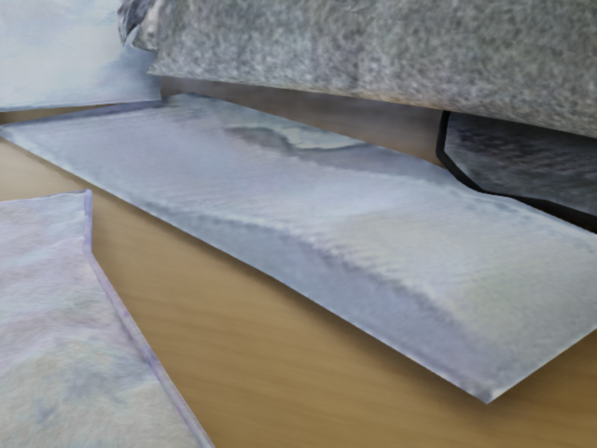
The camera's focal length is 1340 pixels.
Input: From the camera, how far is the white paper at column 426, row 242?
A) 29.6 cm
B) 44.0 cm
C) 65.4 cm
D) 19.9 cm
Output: B
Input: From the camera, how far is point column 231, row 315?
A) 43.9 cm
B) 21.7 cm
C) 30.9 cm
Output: A
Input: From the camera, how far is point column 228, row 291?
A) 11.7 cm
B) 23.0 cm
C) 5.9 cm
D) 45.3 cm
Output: D
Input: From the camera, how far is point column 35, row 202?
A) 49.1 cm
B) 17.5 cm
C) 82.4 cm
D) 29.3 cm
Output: A
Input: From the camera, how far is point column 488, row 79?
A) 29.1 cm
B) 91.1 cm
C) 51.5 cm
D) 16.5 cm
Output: C
